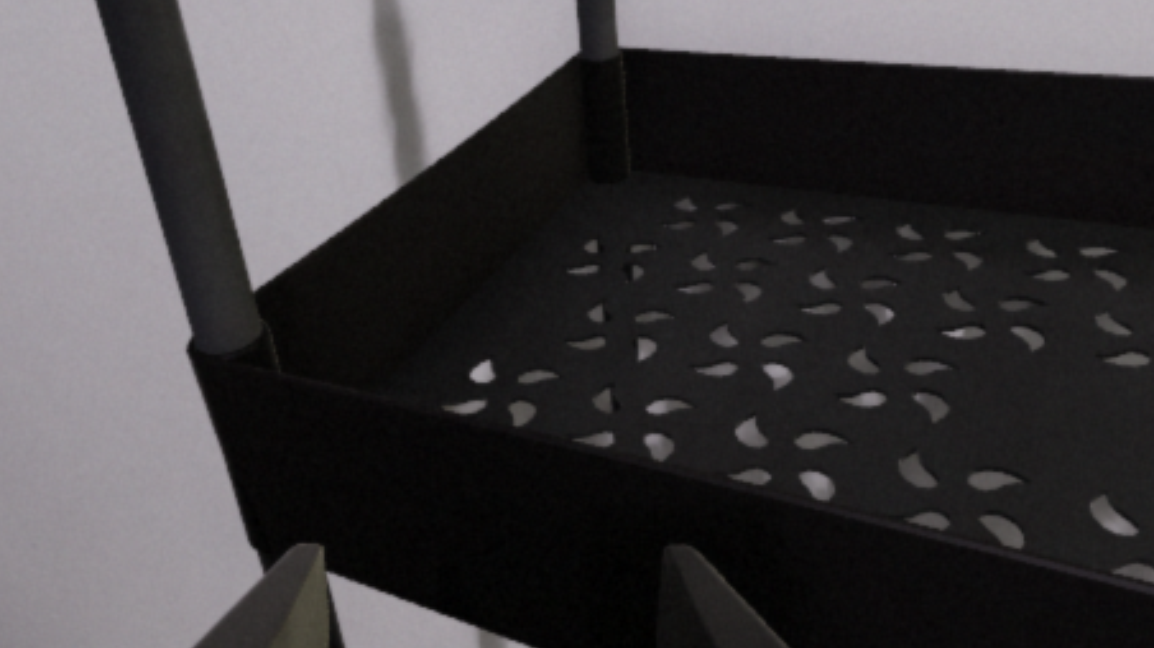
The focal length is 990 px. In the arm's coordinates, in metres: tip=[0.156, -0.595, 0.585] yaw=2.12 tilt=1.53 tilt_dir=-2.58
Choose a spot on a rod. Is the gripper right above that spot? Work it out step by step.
Rod: at (167, 123)
Where the gripper would land: below the picture
Offset right in the picture ≈ -0.053 m
Offset up in the picture ≈ 0.077 m
Picture right, in the arm's axes = (cos(yaw), sin(yaw)) = (cos(2.12), sin(2.12)) = (-0.522, 0.853)
Picture up, in the arm's axes = (-sin(yaw), cos(yaw)) = (-0.853, -0.522)
Move = offset right · picture right + offset up · picture up = -0.053 · (-0.522, 0.853) + 0.077 · (-0.853, -0.522) = (-0.038, -0.085) m
Goal = tip + move = (0.156, -0.595) + (-0.038, -0.085) = (0.118, -0.680) m
Distance to move = √((-0.038)² + (-0.085)²) = 0.093 m
Lined up (within 0.02 m)? 0.093 ≥ 0.02, so no
